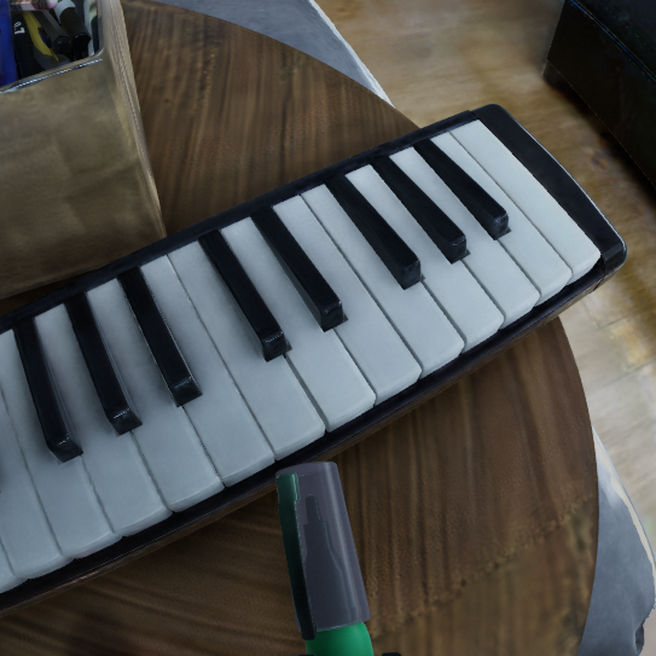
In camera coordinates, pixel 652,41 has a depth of 121 centimeters.
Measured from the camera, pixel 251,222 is 21 centimeters away.
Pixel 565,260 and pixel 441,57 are 183 centimeters apart.
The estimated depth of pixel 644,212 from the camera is 148 centimeters.
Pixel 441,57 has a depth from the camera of 178 centimeters.
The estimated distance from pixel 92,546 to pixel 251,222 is 13 centimeters.
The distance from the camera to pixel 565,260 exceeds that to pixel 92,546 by 5 centimeters.
